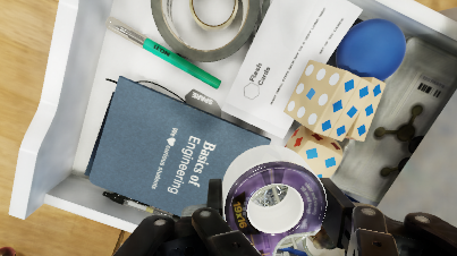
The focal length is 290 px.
> Break down the path from the hand to the green craft knife at [161, 50] into its three gripper-frame parts. [inches]
Left by 3.5 in, up by 3.1 in and forward by 7.0 in.
> Compared with the jaws, is the dark blue book at [192, 143] on the left or the right?
Left.
> Tell me whether the jaws would still fall short of the white rectangular pack at [265, 75] once pushed 4 in along their axis.
Yes.
> Determine the axial distance between the fingertips and the dark blue book at [192, 143]. [inches]
6.1 in.
> In the wrist-mounted camera's frame, is an up or a down shift needed to point at the white rectangular pack at [265, 75]?
Up.
